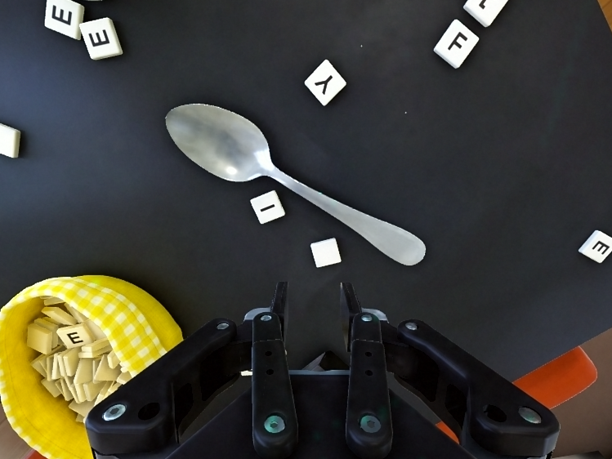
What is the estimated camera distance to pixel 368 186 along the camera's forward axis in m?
0.211

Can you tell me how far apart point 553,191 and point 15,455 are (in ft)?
2.451

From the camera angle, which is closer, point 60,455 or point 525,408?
point 525,408

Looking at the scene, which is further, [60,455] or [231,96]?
[60,455]

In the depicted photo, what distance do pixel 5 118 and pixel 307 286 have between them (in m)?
0.236

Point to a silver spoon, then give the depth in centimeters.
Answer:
[229,140], 19.9 centimeters

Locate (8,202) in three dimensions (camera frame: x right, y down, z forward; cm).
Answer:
(-21.5, -2.0, 21.8)

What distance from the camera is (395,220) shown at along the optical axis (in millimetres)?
219

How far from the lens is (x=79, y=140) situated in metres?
0.204

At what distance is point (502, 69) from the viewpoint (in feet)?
0.616

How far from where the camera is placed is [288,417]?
79 millimetres

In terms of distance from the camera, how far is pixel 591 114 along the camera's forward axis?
195 mm

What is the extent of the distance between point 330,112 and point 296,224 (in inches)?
3.16

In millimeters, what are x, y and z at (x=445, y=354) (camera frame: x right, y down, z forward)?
(51, 46, 109)

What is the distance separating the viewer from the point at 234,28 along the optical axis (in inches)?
7.21

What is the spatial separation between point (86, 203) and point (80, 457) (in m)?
0.203

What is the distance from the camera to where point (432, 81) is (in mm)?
190

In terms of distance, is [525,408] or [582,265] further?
[582,265]
